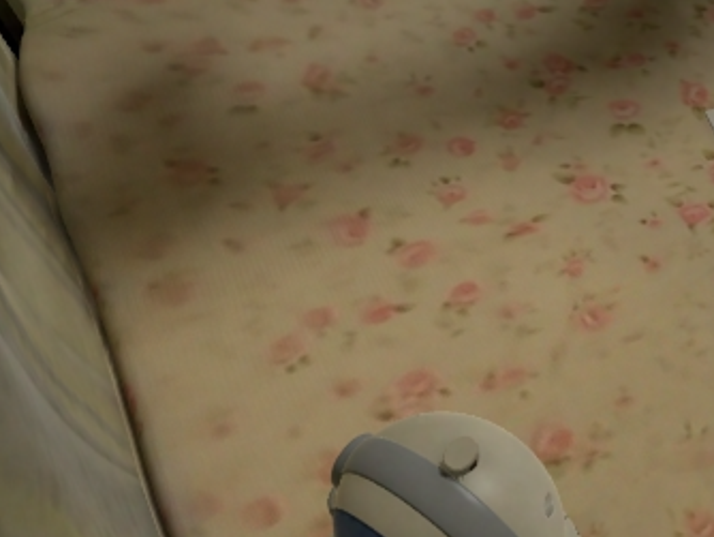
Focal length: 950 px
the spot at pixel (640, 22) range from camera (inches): 27
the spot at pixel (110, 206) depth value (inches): 27
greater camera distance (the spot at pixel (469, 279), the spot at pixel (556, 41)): spot at pixel (556, 41)
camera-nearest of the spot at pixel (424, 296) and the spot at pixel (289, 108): spot at pixel (424, 296)
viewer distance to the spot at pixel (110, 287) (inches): 25
